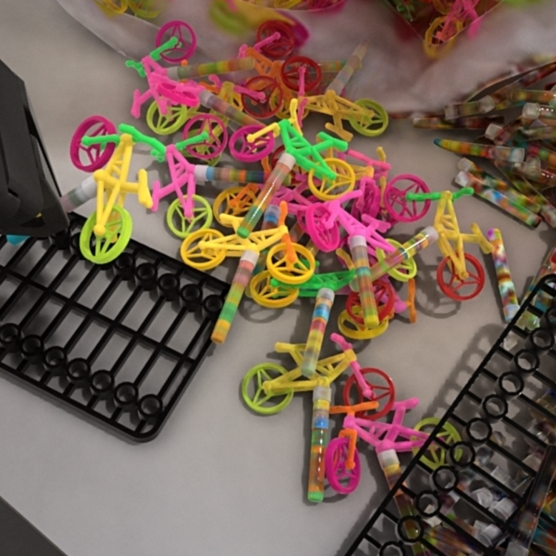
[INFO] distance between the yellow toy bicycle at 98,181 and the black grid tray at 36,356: 0.114 m
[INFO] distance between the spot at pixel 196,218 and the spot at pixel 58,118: 0.128 m
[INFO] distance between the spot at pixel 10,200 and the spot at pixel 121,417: 0.171 m
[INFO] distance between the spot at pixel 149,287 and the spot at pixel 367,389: 0.138 m
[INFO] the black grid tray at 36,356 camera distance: 0.411 m
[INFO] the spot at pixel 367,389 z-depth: 0.405 m
